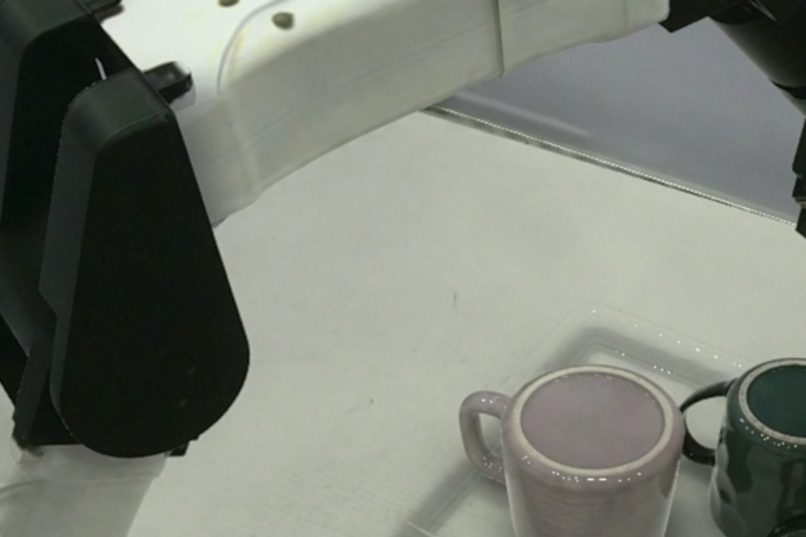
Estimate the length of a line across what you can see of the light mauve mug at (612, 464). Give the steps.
Physical size ≈ 10.4 cm
Opposite edges: (508, 494), (683, 444)
Size in pixels = √((683 − 508)² + (494 − 444)²) = 182 px
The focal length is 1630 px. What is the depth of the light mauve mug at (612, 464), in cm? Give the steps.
Distance from the camera = focal length × physical size ÷ size in pixels = 1630 × 10.4 ÷ 182 = 93.1 cm
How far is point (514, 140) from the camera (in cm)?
127.8
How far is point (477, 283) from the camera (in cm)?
114.9
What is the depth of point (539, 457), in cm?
89.7
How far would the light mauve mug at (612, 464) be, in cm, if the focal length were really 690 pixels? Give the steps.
Distance from the camera = focal length × physical size ÷ size in pixels = 690 × 10.4 ÷ 182 = 39.4 cm
